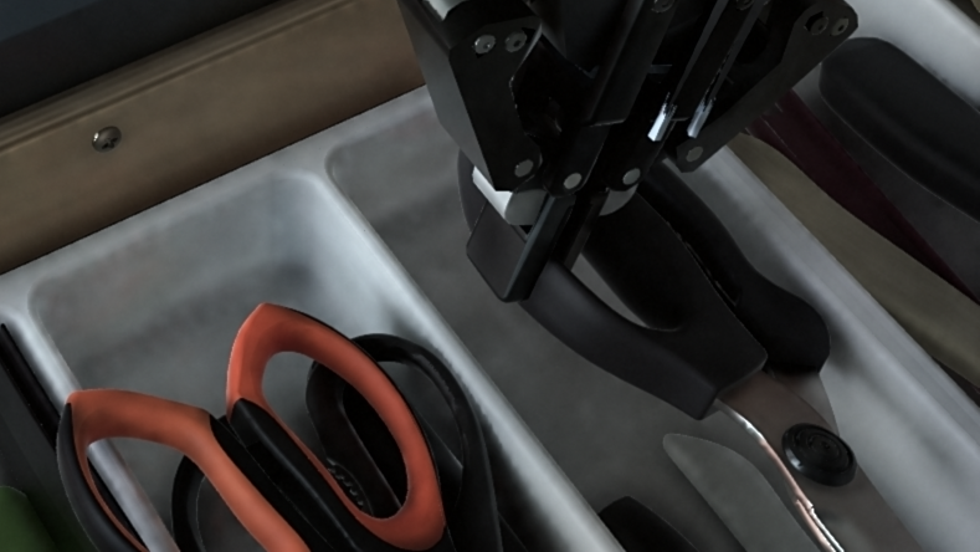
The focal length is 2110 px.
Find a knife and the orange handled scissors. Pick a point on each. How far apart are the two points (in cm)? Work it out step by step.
Knife: at (757, 532), depth ~ 54.9 cm
Orange handled scissors: at (270, 326), depth ~ 55.0 cm
Difference in the image plane ~ 13.8 cm
Depth difference = 55.0 - 54.9 = 0.1 cm
Distance = sqrt(difference in the image plane**2 + depth difference**2) = sqrt(13.8**2 + 0.1**2) = 13.8 cm
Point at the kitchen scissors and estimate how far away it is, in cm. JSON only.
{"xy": [478, 492], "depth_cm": 52.9}
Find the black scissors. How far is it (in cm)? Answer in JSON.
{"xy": [686, 287], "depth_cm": 54.7}
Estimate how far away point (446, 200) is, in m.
0.639
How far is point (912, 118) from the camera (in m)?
0.623
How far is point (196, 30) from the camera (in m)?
0.583
